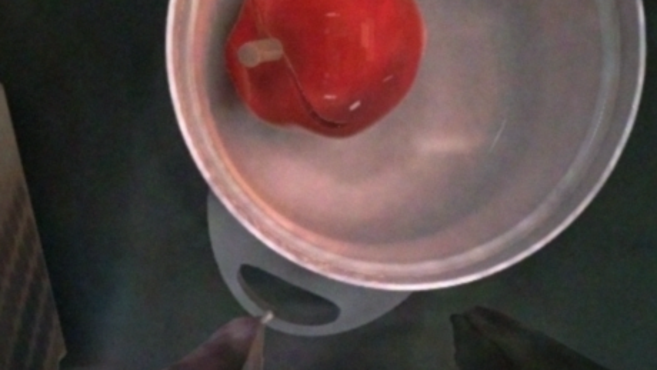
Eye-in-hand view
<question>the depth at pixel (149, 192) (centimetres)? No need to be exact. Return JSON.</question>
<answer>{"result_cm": 19}</answer>
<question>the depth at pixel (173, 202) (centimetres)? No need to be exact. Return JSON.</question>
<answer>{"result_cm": 19}</answer>
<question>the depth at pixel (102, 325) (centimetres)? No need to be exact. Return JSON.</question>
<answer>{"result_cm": 19}</answer>
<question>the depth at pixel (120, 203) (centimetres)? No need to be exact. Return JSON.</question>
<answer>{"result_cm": 19}</answer>
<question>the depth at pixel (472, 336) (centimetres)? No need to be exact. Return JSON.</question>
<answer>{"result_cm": 10}</answer>
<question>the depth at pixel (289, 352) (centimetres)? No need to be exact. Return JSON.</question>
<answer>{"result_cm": 20}</answer>
